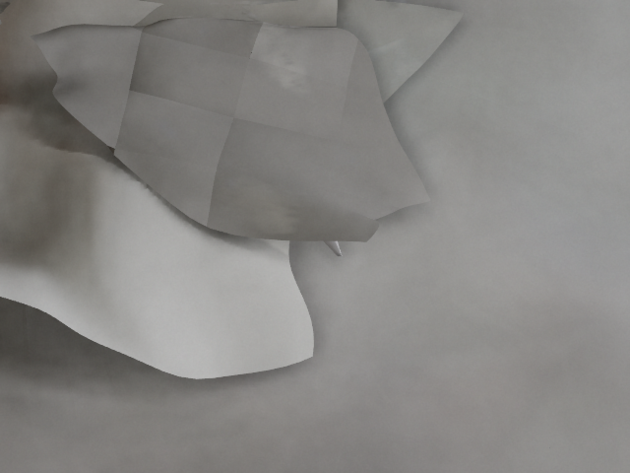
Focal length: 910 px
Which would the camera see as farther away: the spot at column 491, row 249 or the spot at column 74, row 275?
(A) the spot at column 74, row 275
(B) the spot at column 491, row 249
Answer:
(B) the spot at column 491, row 249
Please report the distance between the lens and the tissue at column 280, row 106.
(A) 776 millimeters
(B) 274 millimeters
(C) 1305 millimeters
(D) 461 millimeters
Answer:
(D) 461 millimeters
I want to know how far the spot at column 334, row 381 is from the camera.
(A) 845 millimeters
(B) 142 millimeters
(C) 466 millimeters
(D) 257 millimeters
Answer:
(C) 466 millimeters
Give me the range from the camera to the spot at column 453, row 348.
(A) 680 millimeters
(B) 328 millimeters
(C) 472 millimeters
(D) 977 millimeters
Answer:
(C) 472 millimeters
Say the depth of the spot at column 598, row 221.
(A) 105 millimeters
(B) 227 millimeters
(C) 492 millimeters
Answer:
(C) 492 millimeters
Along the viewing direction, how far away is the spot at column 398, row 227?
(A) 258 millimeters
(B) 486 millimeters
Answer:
(B) 486 millimeters
